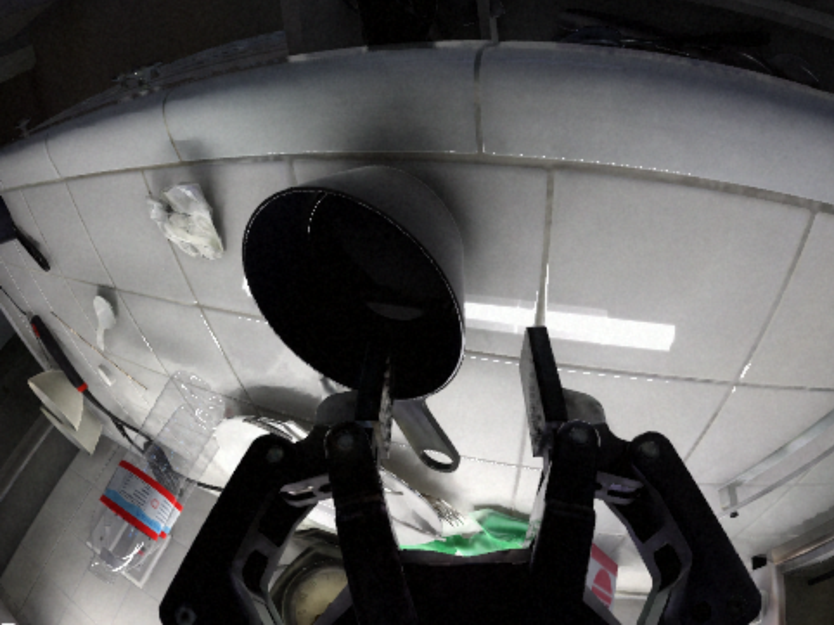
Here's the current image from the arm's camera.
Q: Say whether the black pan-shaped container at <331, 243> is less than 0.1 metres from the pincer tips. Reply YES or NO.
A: YES
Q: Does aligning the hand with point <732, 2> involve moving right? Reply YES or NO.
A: YES
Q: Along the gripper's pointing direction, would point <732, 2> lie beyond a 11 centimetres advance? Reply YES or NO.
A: YES
